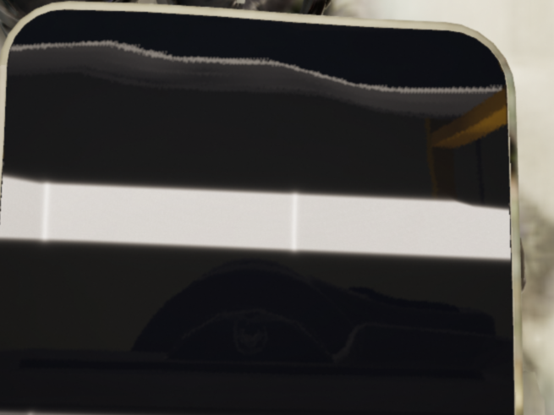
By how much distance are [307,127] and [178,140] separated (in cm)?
1.8

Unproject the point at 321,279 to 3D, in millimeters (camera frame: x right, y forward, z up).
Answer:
(6, 73, -10)

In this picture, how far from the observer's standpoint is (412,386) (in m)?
0.072

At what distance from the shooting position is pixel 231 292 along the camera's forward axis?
7.2 cm

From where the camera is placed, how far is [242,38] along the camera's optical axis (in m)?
0.075

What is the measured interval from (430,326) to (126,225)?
4.3 centimetres

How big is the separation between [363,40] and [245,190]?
0.087ft

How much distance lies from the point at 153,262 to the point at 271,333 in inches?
0.73

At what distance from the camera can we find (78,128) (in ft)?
0.241

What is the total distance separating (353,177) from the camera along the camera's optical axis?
74 millimetres

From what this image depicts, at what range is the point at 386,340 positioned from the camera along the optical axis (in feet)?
0.238

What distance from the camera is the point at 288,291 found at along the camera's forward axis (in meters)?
0.073

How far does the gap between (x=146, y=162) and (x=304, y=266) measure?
0.026m

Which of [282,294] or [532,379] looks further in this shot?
[532,379]

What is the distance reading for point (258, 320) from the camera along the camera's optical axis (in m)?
0.072

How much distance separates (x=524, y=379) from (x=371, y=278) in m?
0.082

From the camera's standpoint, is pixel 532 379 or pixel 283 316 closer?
pixel 283 316

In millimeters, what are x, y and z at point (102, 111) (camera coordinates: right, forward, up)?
(-24, 74, 13)

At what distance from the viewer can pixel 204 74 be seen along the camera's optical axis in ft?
0.245

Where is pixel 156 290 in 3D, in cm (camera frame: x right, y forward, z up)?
(-1.6, 7.2, -1.1)
